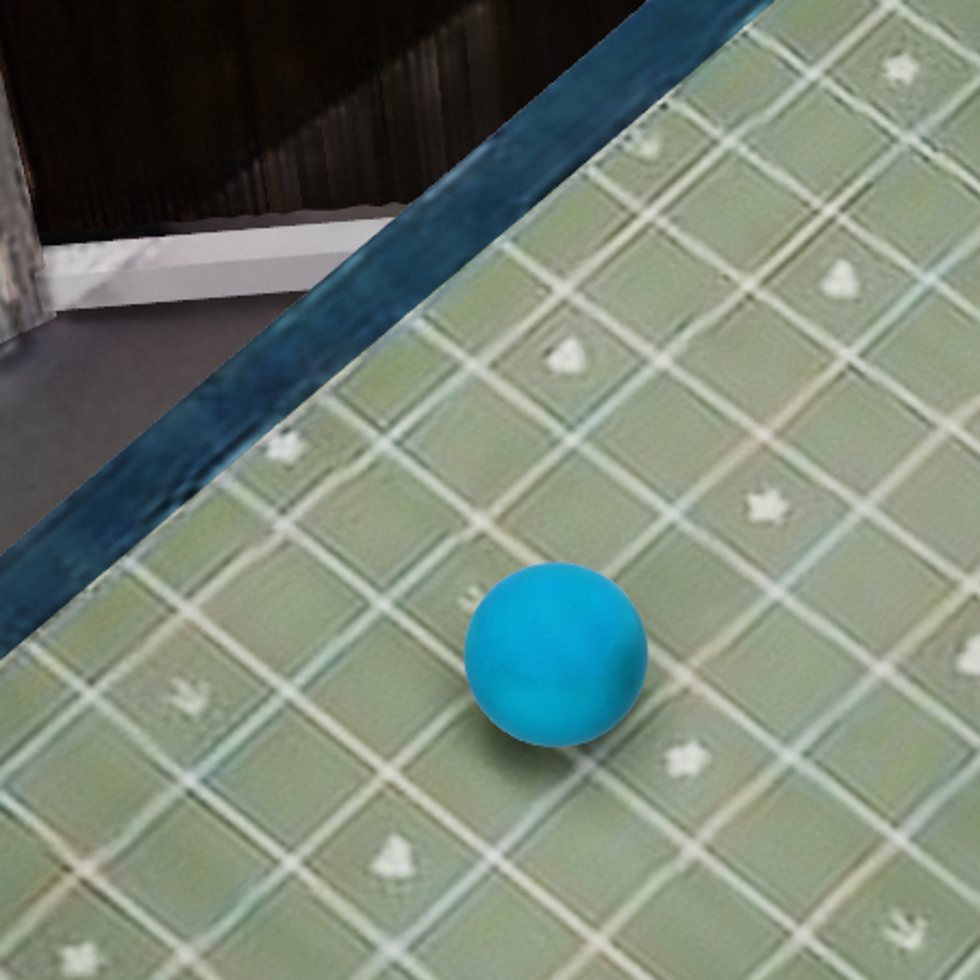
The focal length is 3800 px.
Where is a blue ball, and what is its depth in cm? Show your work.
Position in the image: (566, 635)
Endpoints: (462, 655), (647, 655)
Size in the image = 647 - 462 = 185 px
Actual size ≈ 6.3 cm
Distance from the camera = focal length × actual size / size in the image = 3800 × 6.3 / 185 = 129.4 cm
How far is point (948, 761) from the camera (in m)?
1.313
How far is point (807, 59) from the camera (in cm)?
149.5
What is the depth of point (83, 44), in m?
2.162
